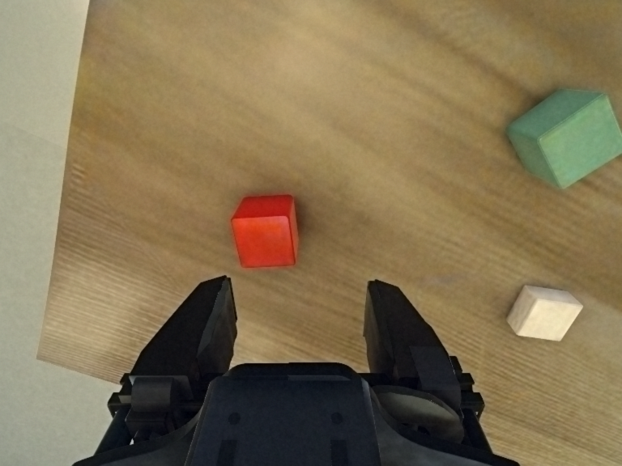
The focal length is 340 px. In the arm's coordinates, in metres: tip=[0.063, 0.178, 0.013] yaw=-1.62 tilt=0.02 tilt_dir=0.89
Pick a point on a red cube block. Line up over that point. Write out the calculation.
Red cube block: pixel (257, 217)
Going straight down, the gripper lands at: (305, 222)
Gap right in the image ≈ -0.023 m
Gap up in the image ≈ 0.017 m
Image right, in the arm's axes = (cos(yaw), sin(yaw)) = (cos(-1.62), sin(-1.62)) = (-0.049, -0.999)
Image up, in the arm's axes = (-sin(yaw), cos(yaw)) = (0.999, -0.049)
Move = gap right * image right + gap up * image up = -0.023 * (-0.049, -0.999) + 0.017 * (0.999, -0.049) = (0.018, 0.022) m
Target = tip + move = (0.063, 0.178) + (0.018, 0.022) = (0.081, 0.200) m
Distance to move = sqrt(0.018^2 + 0.022^2) = 0.028 m
Lined up before the move (within 0.02 m)? 0.028 >= 0.02, so no
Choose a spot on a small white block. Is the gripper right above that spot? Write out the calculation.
Small white block: pixel (552, 321)
Going straight down, the gripper lands at: (305, 222)
Gap right in the image ≈ 0.153 m
Gap up in the image ≈ -0.060 m
Image right, in the arm's axes = (cos(yaw), sin(yaw)) = (cos(-1.62), sin(-1.62)) = (-0.049, -0.999)
Image up, in the arm's axes = (-sin(yaw), cos(yaw)) = (0.999, -0.049)
Move = gap right * image right + gap up * image up = 0.153 * (-0.049, -0.999) + (-0.060) * (0.999, -0.049) = (-0.067, -0.150) m
Target = tip + move = (0.063, 0.178) + (-0.067, -0.150) = (-0.004, 0.028) m
Distance to move = sqrt((-0.067)^2 + (-0.150)^2) = 0.164 m
Lined up (within 0.02 m)? 0.164 >= 0.02, so no
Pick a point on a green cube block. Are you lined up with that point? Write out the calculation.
Green cube block: pixel (559, 124)
Going straight down, the gripper lands at: (305, 222)
Gap right in the image ≈ 0.109 m
Gap up in the image ≈ 0.060 m
Image right, in the arm's axes = (cos(yaw), sin(yaw)) = (cos(-1.62), sin(-1.62)) = (-0.049, -0.999)
Image up, in the arm's axes = (-sin(yaw), cos(yaw)) = (0.999, -0.049)
Move = gap right * image right + gap up * image up = 0.109 * (-0.049, -0.999) + 0.060 * (0.999, -0.049) = (0.055, -0.112) m
Target = tip + move = (0.063, 0.178) + (0.055, -0.112) = (0.118, 0.066) m
Distance to move = sqrt(0.055^2 + (-0.112)^2) = 0.125 m
Lined up (within 0.02 m)? 0.125 >= 0.02, so no
